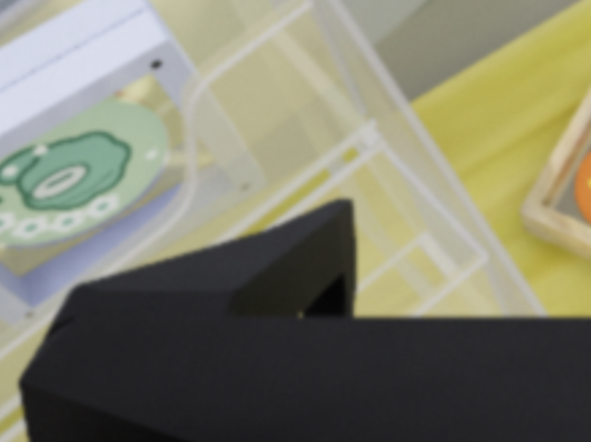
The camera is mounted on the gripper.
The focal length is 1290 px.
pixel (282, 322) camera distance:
5.3 inches
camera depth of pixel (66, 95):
10.2 inches
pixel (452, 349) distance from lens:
5.1 inches
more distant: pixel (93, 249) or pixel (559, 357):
Pixel (93, 249)
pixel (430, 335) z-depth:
5.2 inches
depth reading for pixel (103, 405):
5.1 inches
